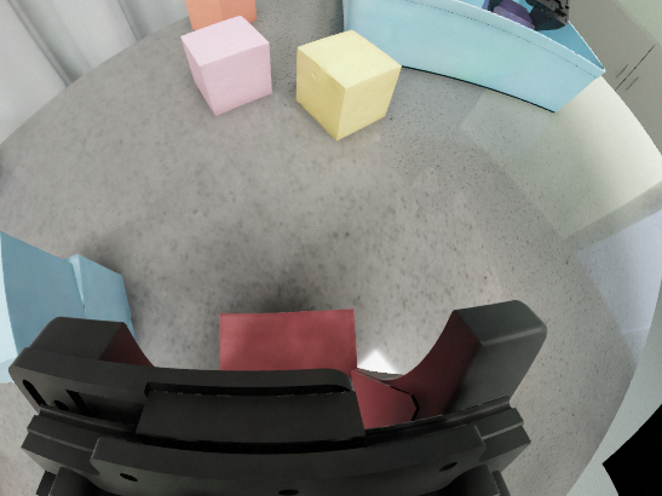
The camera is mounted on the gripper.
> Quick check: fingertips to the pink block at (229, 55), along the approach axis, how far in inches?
~5.6 in.
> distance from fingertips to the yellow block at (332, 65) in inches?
~8.2 in.
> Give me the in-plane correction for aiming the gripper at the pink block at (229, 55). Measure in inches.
1.6 in to the left, 6.7 in up.
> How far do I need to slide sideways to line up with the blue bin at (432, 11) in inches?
5.4 in to the right.
